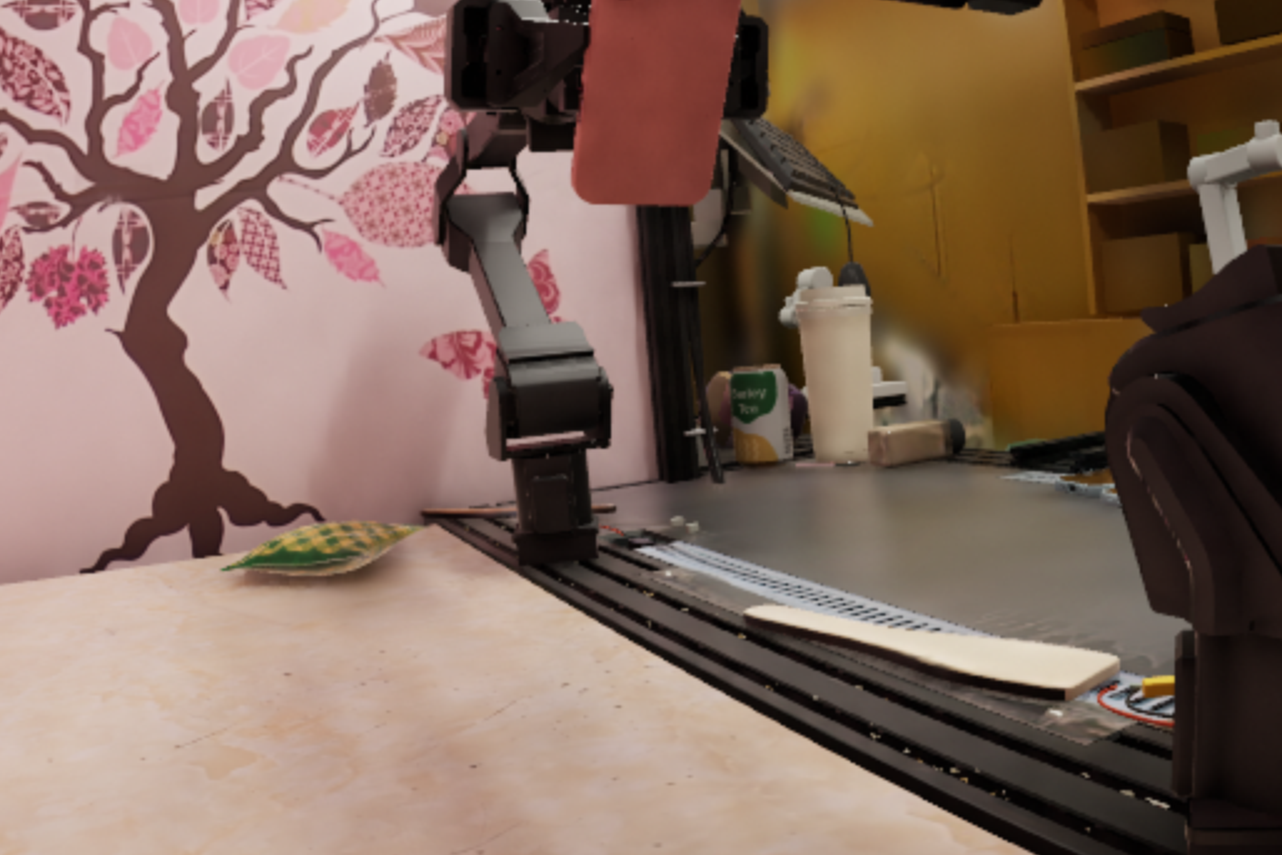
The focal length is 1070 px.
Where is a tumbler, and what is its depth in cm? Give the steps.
Location: (839, 347)
Edges: (834, 316), (843, 458)
Apparent size = √((843 − 834)² + (458 − 316)²) = 142 px
Actual size ≈ 15.6 cm
Depth = focal length × actual size ÷ apparent size = 1070 × 15.6 ÷ 142 = 117.5 cm
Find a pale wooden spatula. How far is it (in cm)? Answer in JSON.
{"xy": [973, 661], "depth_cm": 45.1}
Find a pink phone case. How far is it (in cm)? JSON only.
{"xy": [637, 76], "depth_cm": 50.0}
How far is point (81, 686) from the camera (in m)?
0.498
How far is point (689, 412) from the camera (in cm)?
115.2
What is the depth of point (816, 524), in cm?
83.9
